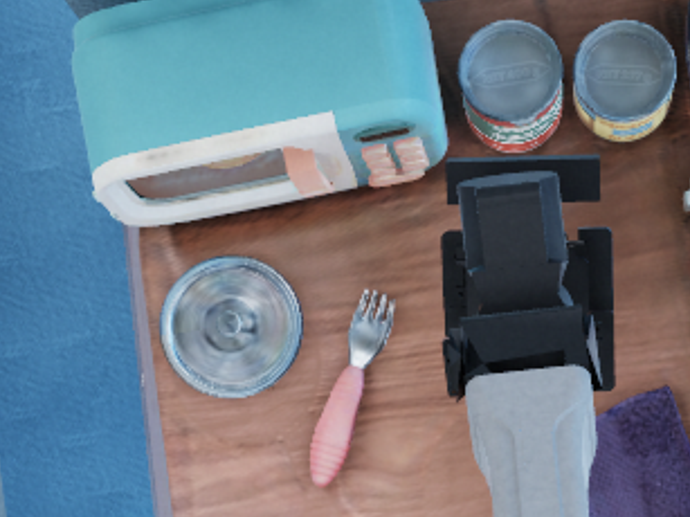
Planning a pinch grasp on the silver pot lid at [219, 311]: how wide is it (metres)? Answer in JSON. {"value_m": 0.10}
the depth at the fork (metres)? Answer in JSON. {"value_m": 1.49}
